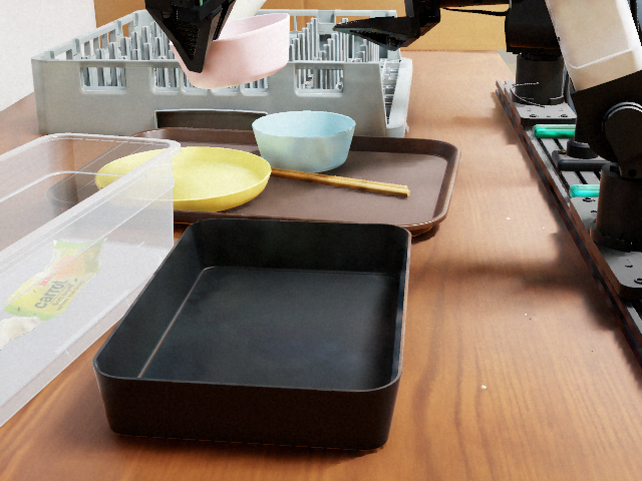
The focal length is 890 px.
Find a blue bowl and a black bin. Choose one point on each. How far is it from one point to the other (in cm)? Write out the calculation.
Blue bowl: at (333, 135), depth ≈ 98.3 cm
Black bin: at (200, 329), depth ≈ 66.4 cm
Difference across the image ≈ 20.9 cm
Depth difference = 98.3 - 66.4 = 31.9 cm
Total distance = √(difference across the image² + depth difference²) = √(20.9² + 31.9²) = 38.1 cm
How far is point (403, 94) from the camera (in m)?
1.312
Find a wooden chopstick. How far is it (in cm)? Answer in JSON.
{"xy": [319, 179], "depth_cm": 96.7}
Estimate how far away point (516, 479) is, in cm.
49.9
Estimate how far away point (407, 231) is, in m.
0.727
